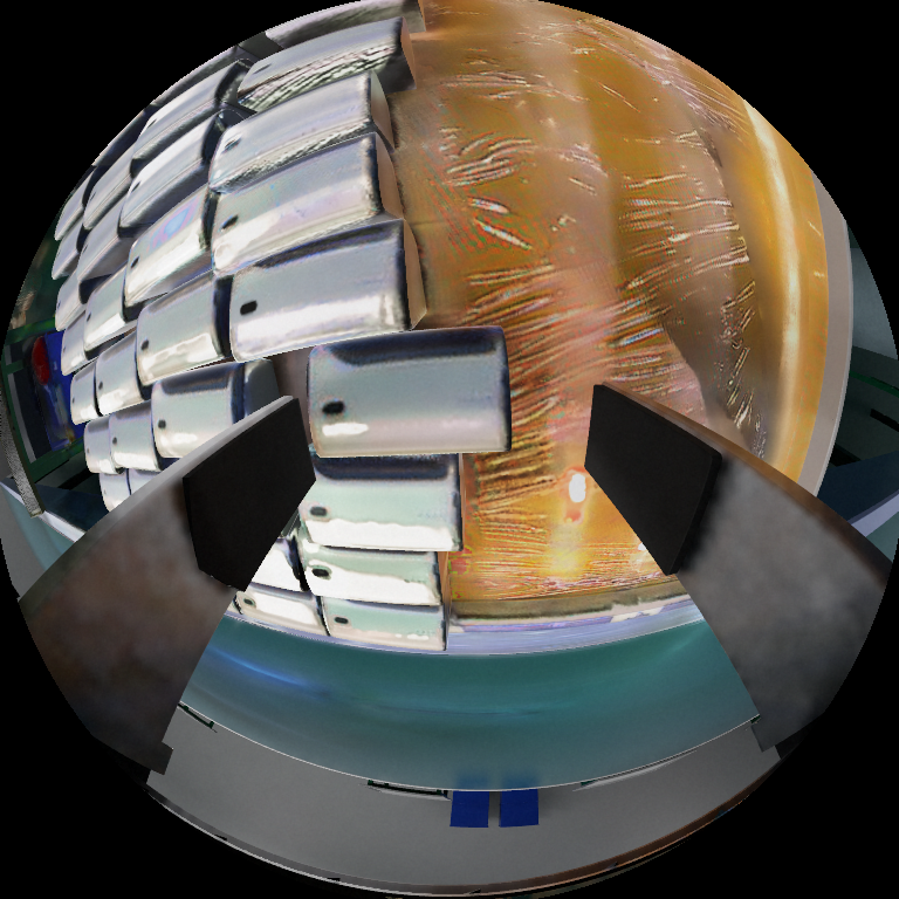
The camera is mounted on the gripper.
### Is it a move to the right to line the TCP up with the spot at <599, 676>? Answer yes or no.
Yes.

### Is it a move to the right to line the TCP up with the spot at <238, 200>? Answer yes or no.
No.

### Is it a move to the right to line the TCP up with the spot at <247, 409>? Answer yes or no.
No.

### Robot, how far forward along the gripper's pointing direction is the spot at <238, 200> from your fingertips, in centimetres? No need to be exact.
~1 cm.

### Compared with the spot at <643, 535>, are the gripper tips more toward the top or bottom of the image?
Top.

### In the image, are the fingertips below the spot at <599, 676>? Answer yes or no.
No.

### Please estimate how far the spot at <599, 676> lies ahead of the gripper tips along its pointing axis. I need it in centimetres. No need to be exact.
~3 cm.

